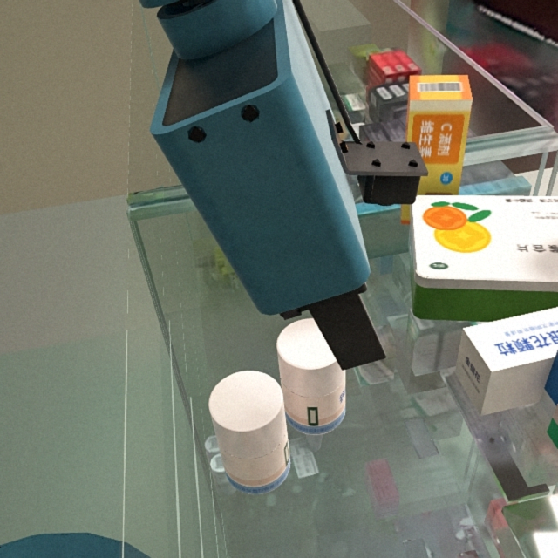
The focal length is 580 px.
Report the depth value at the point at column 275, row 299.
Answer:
around 21.7 cm
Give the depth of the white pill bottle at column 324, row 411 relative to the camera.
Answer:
around 35.5 cm
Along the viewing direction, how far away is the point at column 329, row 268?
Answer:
around 20.8 cm
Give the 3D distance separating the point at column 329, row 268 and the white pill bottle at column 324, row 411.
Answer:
around 17.0 cm
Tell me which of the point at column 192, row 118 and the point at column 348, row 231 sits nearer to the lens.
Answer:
the point at column 192, row 118
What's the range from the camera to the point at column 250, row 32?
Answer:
around 20.5 cm
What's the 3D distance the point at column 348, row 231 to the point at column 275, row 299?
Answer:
around 3.8 cm
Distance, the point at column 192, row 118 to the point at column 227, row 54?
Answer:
around 4.2 cm
